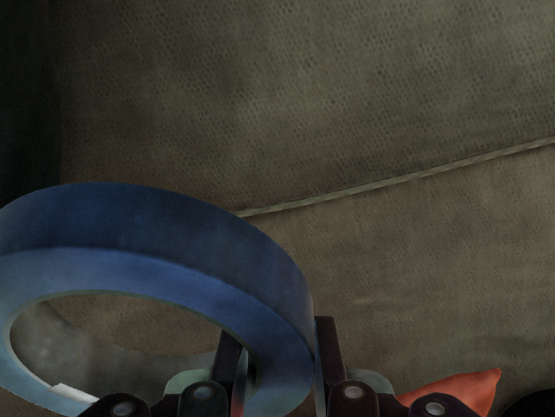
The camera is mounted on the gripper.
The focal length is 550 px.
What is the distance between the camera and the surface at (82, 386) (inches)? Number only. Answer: 7.5
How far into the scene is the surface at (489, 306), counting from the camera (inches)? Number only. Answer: 14.8
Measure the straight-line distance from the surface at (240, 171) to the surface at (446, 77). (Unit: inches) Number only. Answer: 4.8
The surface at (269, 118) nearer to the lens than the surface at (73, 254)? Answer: No.
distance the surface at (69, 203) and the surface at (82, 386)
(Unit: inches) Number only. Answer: 3.2
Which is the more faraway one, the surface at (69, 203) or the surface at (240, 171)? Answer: surface at (240, 171)
